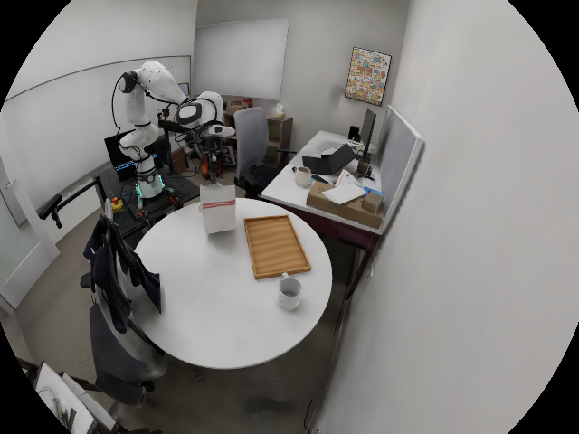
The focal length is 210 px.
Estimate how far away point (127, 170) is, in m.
1.20
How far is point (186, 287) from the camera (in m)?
0.71
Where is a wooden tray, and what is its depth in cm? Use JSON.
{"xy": [267, 239], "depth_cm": 96.1}
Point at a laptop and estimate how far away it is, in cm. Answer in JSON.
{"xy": [340, 155], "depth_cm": 165.8}
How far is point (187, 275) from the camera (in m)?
0.76
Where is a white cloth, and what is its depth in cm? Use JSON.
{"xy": [216, 201], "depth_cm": 77.9}
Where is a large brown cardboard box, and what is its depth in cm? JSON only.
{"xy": [363, 216], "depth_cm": 111.3}
